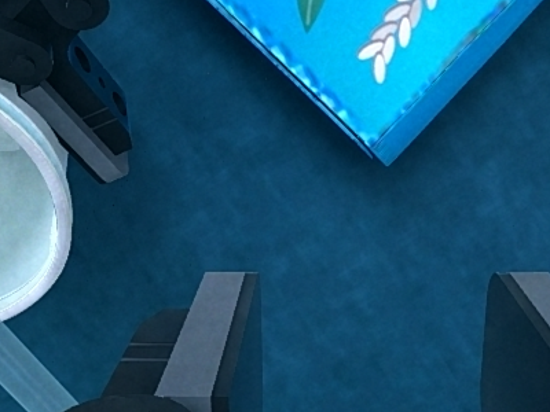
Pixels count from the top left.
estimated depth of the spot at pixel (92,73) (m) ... 0.202
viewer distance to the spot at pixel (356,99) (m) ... 0.226
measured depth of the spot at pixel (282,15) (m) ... 0.231
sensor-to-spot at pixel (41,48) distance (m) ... 0.180
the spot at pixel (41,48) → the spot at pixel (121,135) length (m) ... 0.035
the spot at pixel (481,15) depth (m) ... 0.220
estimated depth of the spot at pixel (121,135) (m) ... 0.209
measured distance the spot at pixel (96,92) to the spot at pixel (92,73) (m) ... 0.005
